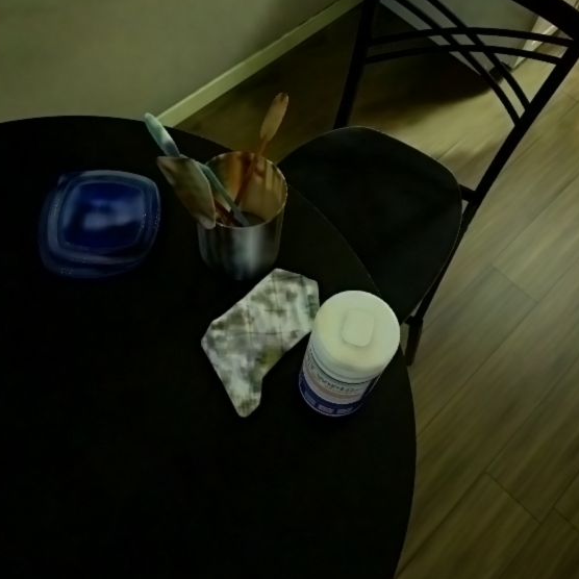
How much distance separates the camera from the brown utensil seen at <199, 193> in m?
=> 0.81m.
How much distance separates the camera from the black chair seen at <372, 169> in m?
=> 1.49m.
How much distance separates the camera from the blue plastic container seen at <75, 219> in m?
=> 1.02m.
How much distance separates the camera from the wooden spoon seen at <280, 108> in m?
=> 0.93m.
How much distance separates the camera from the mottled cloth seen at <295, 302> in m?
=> 0.99m.
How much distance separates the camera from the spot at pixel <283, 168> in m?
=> 1.48m.
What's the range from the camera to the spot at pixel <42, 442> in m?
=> 0.89m.
